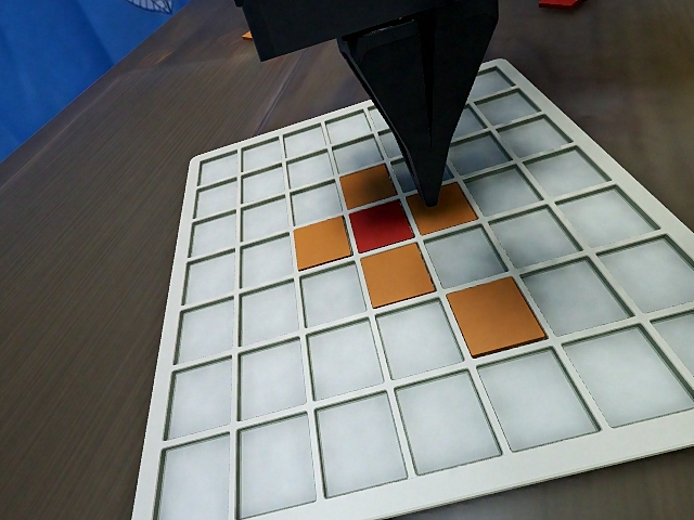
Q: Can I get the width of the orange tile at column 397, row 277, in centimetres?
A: 2.5 cm
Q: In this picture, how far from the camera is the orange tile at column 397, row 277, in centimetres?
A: 14.9 cm
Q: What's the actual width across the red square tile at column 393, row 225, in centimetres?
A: 2.5 cm
